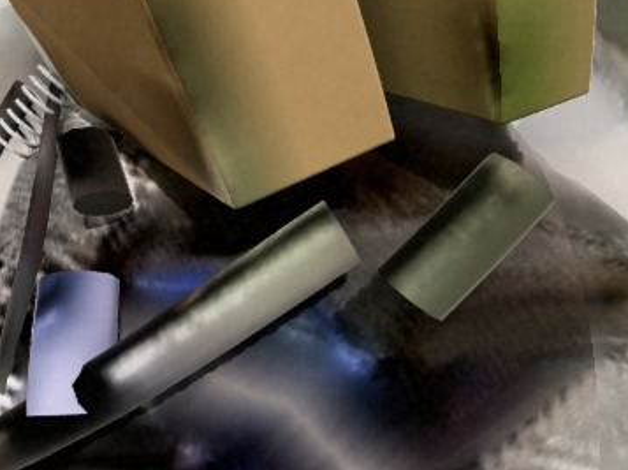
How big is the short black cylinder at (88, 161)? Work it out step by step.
Actual size: about 2.3 cm
Endpoints: (78, 128), (106, 214)
Apparent size = sqrt((106 - 78)^2 + (214 - 128)^2) = 90 px
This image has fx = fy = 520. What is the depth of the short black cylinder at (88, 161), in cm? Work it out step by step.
Distance = focal length * actual size / apparent size = 520 * 2.3 / 90 = 13.3 cm
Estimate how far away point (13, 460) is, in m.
0.102
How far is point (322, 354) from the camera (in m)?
0.112
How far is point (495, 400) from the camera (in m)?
0.097
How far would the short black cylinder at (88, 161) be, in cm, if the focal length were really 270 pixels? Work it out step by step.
Distance = focal length * actual size / apparent size = 270 * 2.3 / 90 = 6.9 cm
